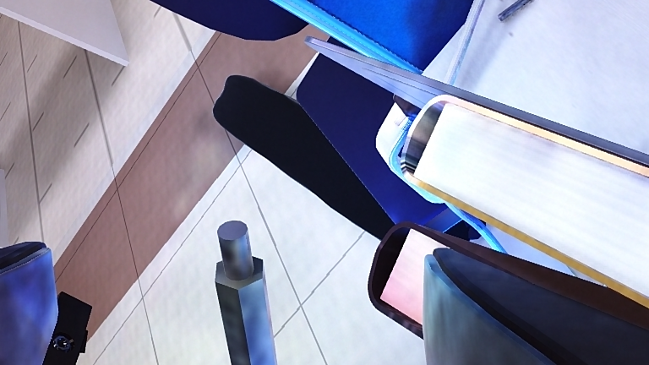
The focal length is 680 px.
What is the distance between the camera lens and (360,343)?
4.890 ft

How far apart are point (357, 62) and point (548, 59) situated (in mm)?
265

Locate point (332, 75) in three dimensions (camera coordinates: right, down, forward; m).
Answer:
(0.013, -0.172, 1.084)

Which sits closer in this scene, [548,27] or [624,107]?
[624,107]

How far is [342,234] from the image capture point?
1627 mm

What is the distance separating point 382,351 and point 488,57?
106.4cm

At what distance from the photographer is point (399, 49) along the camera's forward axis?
495 mm

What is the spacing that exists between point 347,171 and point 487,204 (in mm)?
1334

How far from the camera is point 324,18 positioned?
0.451 metres

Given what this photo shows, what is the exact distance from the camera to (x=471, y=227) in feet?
4.263

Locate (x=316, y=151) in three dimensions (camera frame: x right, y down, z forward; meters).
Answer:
(-0.019, -0.072, 1.586)

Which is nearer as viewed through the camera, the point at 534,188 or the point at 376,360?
the point at 534,188

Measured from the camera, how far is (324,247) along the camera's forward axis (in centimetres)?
166.1

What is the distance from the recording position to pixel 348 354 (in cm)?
150.7

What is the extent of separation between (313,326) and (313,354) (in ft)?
0.213

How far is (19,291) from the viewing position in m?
0.072

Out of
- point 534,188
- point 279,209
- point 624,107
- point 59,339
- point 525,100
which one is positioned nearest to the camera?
point 534,188

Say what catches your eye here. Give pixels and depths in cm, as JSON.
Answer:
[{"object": "steel spacer", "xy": [232, 291], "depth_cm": 6.8}, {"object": "thick book", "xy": [569, 205], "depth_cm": 14.1}]
